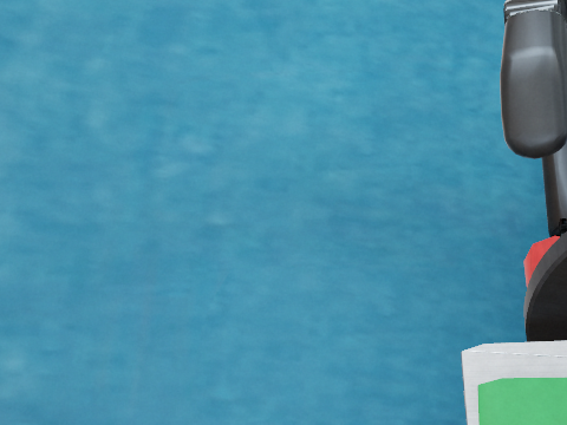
Q1. What's the z-distance of the surface at (x=539, y=268) from the camera?
A1. ~61.5 cm.

Q2. What's the z-distance of the surface at (x=510, y=252) from the camera?
A2. ~74.7 cm.

Q3. What's the z-distance of the surface at (x=34, y=385) from the camera?
A3. ~70.9 cm.

Q4. What's the z-distance of the surface at (x=281, y=396) from the camera?
A4. ~69.7 cm.

Q5. What's the z-distance of the surface at (x=435, y=31) from the camera?
A5. ~85.6 cm.

Q6. What's the z-distance of the surface at (x=507, y=404) from the camera?
A6. ~52.2 cm.

